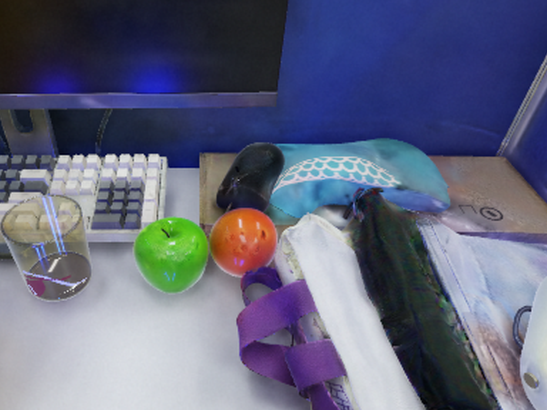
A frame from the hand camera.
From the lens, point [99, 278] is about 47.0 centimetres away.
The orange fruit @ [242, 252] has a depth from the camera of 44.7 centimetres.
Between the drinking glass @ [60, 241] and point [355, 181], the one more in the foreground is the drinking glass @ [60, 241].
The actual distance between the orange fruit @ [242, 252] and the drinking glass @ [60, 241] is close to 17.9 centimetres.
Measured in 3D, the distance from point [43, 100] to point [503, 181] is 58.2 centimetres.
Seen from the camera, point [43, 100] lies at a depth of 42.3 centimetres.
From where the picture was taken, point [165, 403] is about 36.7 centimetres away.
